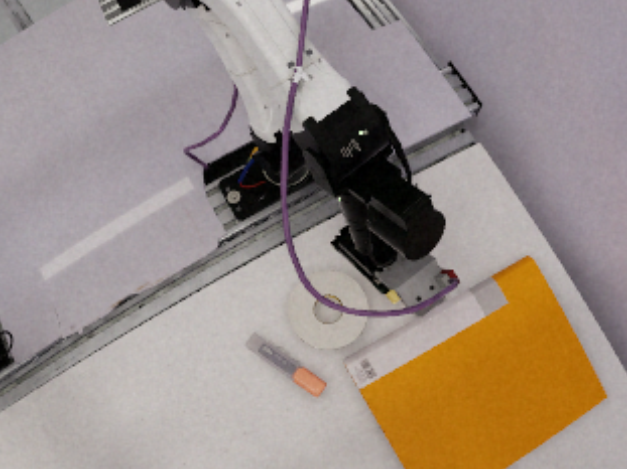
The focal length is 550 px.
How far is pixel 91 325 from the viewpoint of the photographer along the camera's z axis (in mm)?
756

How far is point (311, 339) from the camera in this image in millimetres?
719

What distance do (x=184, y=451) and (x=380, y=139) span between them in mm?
482

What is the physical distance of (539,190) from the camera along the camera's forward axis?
31.20 inches

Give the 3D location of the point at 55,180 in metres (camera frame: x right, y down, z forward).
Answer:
(-0.416, -0.095, 0.813)

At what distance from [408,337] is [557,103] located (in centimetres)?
37.2

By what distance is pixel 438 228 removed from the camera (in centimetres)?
53.1

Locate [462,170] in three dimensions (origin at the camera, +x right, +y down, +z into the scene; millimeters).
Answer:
(224, -101, 804)

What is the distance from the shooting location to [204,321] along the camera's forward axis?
741mm

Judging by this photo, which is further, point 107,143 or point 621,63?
point 107,143

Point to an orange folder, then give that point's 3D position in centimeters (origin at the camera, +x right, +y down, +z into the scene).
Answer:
(470, 425), at (20.9, 25.6, 67.7)

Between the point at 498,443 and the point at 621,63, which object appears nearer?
the point at 621,63

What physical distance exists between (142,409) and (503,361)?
0.51 m

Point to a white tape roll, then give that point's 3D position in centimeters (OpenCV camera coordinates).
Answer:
(343, 331), at (4.0, 12.9, 72.1)

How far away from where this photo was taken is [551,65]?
2.051 ft

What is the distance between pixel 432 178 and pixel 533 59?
23.6cm

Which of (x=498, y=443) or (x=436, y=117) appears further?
(x=436, y=117)

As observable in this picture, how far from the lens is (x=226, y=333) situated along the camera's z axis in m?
0.73

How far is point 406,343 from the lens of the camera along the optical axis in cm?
70.8
